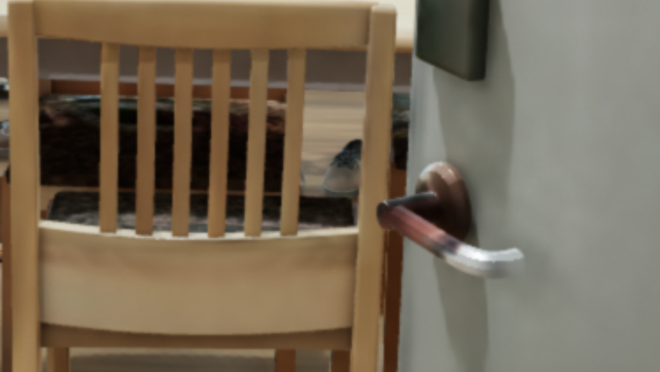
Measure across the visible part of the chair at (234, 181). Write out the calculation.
Actual size ~ 46.6 cm
Edges: (10, 181), (386, 181)
Size in pixels = 386 - 10 = 376 px
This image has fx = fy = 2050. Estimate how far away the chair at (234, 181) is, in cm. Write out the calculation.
Depth = focal length * actual size / size in pixels = 2050 * 46.6 / 376 = 254.1 cm
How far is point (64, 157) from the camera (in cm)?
317.4
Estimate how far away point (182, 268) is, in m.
2.574
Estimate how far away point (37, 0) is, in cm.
244.8
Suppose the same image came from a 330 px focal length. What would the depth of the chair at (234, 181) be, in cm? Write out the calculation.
Depth = focal length * actual size / size in pixels = 330 * 46.6 / 376 = 40.9 cm
